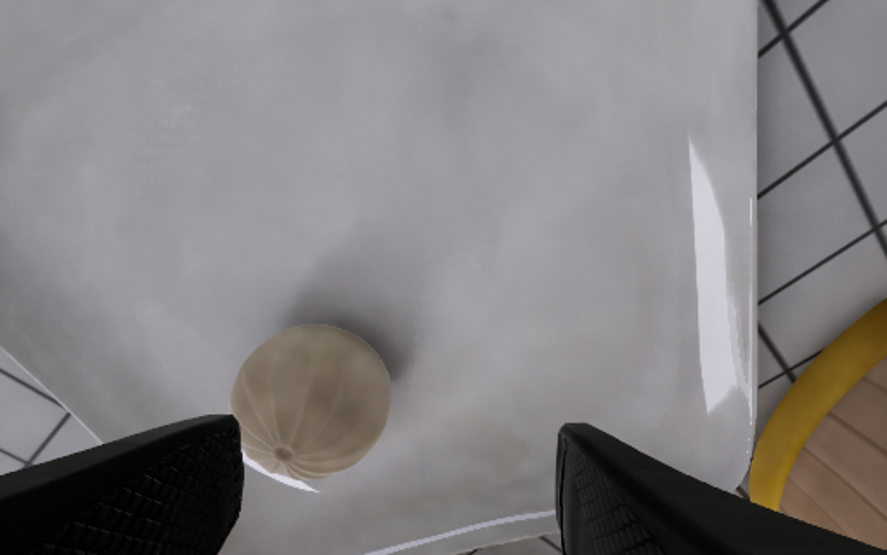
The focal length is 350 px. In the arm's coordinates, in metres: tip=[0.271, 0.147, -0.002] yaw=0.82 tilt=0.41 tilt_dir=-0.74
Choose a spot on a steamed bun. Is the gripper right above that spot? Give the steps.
Steamed bun: pixel (309, 373)
Spot straight below the gripper: (418, 325)
Error right in the image ≈ -0.030 m
Error up in the image ≈ 0.002 m
Image right, in the arm's axes = (cos(yaw), sin(yaw)) = (cos(0.82), sin(0.82)) = (0.682, 0.731)
Image up, in the arm's axes = (-sin(yaw), cos(yaw)) = (-0.731, 0.682)
Move = error right × image right + error up × image up = -0.030 × (0.682, 0.731) + 0.002 × (-0.731, 0.682) = (-0.022, -0.021) m
Target = tip + move = (0.271, 0.147) + (-0.022, -0.021) = (0.249, 0.126) m
Length of the move = √((-0.022)² + (-0.021)²) = 0.030 m
Lined up (within 0.02 m)? 0.030 ≥ 0.02, so no
